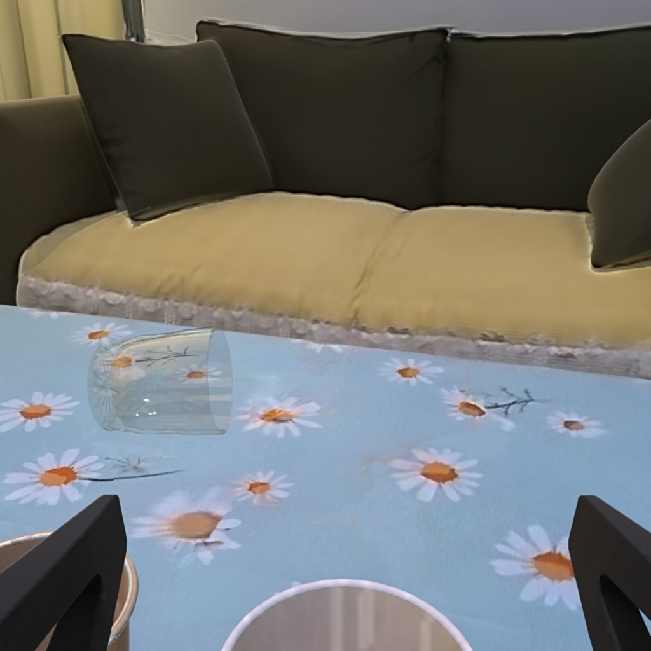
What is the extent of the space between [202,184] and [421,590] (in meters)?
1.034

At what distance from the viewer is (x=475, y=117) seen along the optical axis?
1.335 m

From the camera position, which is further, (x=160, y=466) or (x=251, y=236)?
(x=251, y=236)

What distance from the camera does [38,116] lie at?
115.1cm

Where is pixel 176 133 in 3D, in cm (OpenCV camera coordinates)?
(-27.0, -34.8, 122.2)

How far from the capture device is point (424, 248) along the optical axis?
1.076 meters

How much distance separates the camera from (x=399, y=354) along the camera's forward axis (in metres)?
0.639

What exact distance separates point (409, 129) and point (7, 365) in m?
1.003

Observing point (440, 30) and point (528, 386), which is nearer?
point (528, 386)

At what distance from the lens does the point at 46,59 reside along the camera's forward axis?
155.0 cm

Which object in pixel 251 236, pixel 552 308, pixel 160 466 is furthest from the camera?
pixel 251 236

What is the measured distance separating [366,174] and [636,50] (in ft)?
1.778

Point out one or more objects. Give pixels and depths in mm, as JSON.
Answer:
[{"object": "clear tumbler", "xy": [157, 398], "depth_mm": 462}]

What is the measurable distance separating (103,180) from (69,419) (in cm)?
87.0

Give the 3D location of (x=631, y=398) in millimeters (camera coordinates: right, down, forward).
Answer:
(252, 60, 557)

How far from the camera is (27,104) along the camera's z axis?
115.0 cm

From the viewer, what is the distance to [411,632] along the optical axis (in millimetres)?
224

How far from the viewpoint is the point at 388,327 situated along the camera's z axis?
949 millimetres
